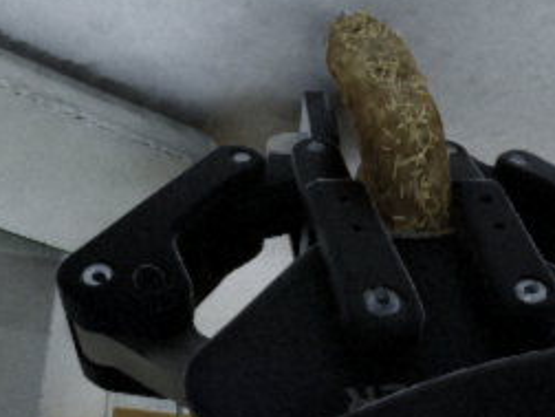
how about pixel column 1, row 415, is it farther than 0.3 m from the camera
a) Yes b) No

b

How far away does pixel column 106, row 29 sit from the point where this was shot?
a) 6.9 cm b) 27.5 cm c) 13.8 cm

c

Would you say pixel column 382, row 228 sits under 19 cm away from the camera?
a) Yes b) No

a

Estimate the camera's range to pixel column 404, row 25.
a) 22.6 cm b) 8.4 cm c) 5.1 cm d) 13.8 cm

d

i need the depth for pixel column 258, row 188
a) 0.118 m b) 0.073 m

a

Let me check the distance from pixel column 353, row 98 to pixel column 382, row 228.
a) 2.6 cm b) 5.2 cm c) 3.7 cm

c

